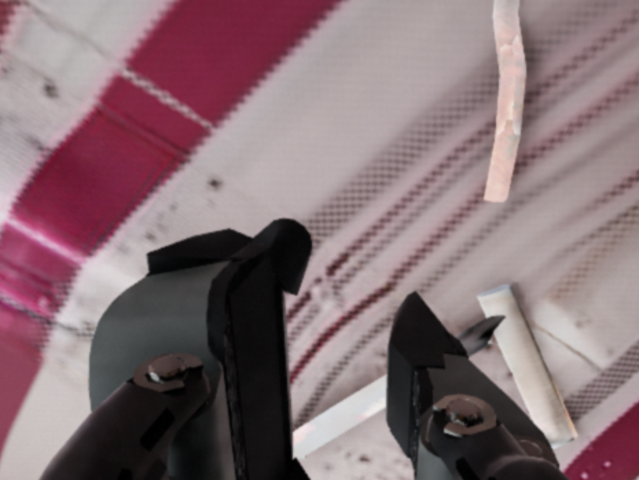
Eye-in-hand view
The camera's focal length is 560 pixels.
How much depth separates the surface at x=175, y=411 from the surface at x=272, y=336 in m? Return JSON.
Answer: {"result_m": 0.035}
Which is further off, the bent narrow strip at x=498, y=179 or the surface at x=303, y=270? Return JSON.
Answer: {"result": "bent narrow strip at x=498, y=179"}
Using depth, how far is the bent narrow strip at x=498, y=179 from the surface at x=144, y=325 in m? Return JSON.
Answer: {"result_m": 0.104}
